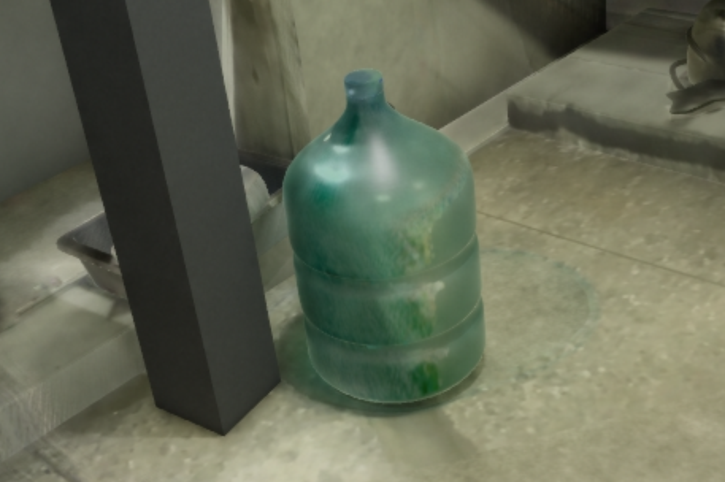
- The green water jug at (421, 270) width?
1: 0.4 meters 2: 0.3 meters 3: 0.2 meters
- 2
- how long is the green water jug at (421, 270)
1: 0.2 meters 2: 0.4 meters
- 2
